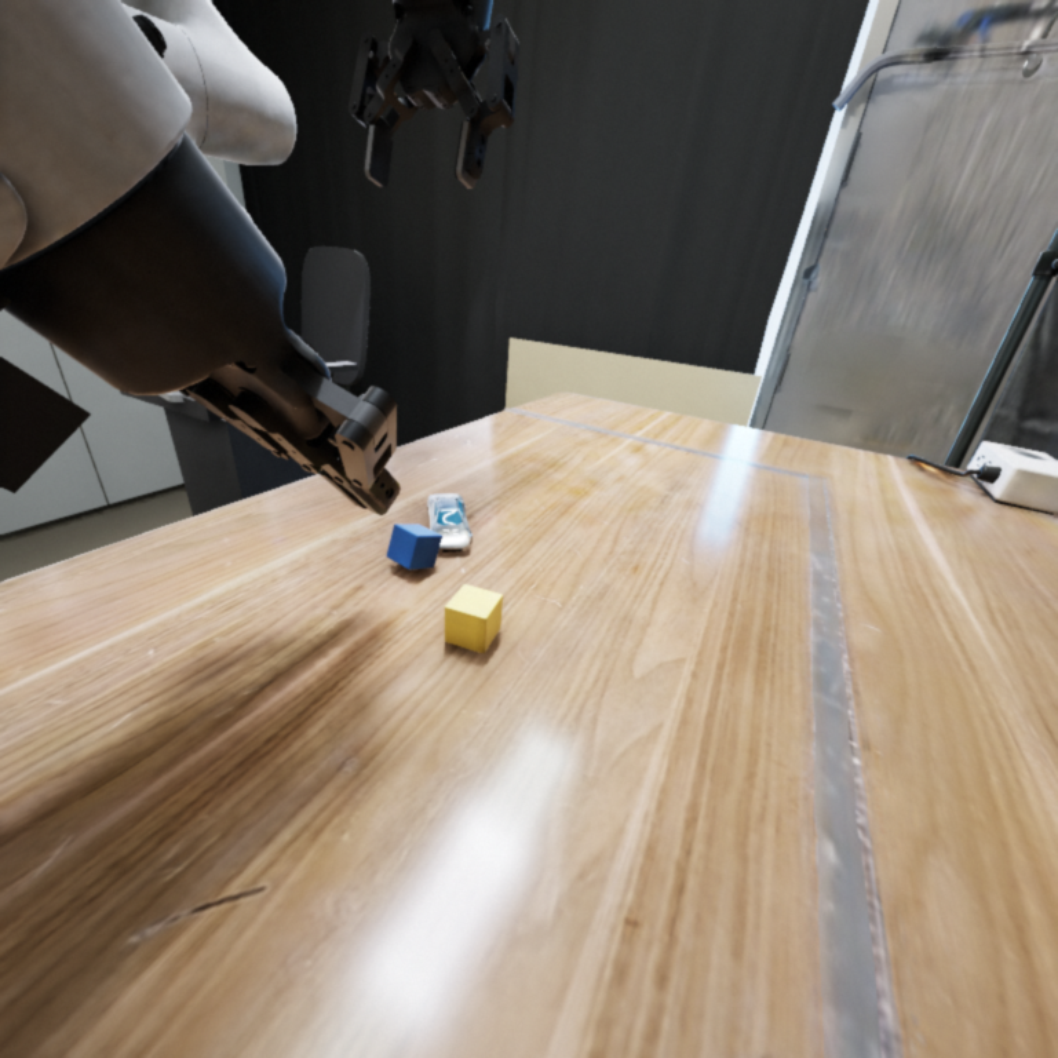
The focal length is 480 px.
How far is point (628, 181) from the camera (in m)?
1.758
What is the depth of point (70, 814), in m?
0.181
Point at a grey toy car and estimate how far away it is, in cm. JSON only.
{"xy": [448, 511], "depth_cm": 39.0}
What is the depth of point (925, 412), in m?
1.645
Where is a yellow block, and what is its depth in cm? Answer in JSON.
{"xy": [478, 631], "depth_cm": 26.9}
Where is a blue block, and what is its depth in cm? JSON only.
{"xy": [401, 547], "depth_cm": 33.4}
